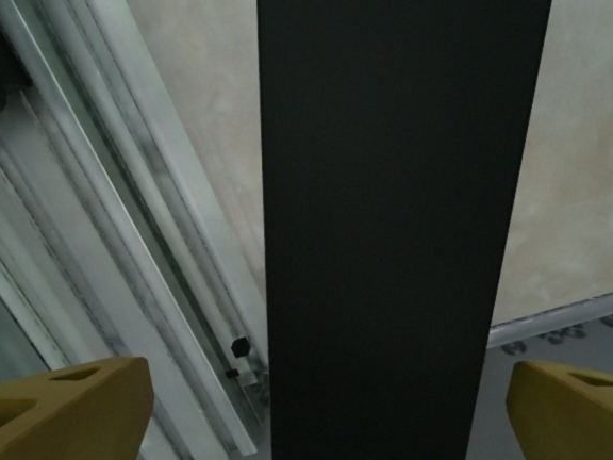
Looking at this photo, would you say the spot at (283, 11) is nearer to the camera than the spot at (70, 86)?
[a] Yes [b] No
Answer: [a]
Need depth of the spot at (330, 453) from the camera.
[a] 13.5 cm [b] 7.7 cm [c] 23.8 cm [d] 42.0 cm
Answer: [b]
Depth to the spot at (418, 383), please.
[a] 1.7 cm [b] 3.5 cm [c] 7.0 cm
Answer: [c]
